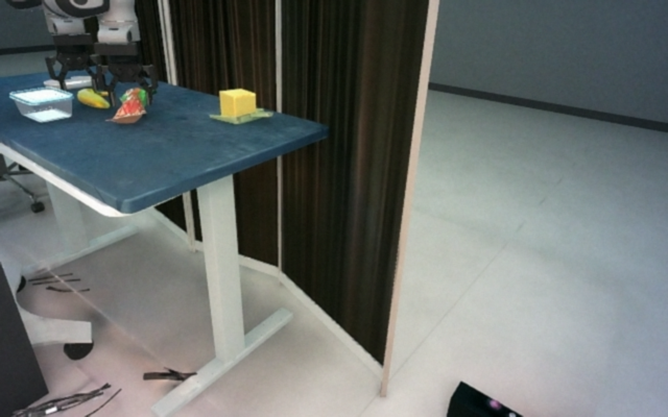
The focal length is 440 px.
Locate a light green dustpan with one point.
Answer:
[244, 118]

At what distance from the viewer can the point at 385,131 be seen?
105.3 centimetres

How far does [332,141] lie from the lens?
4.056 ft

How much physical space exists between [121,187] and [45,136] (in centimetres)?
39.2

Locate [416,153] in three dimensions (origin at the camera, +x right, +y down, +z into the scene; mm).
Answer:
(182, -120, 976)

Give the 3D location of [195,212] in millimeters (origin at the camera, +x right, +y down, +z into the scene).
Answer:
(-573, 15, 1841)

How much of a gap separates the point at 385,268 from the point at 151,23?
3.979 ft

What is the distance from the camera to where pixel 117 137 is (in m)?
1.065

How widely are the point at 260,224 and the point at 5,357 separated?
85.4 cm

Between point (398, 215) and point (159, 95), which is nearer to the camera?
point (398, 215)

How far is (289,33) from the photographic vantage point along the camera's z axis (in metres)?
1.271

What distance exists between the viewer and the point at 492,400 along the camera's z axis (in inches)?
47.07

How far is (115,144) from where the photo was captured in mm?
1020

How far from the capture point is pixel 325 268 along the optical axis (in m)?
1.443

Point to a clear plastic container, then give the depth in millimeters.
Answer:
[60,113], 1158 millimeters

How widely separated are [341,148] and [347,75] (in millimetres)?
196

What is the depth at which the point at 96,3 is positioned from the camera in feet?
3.286

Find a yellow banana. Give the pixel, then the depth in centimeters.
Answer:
(98,102), 124.9 centimeters

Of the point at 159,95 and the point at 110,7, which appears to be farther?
the point at 159,95

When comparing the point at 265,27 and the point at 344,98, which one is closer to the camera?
the point at 344,98
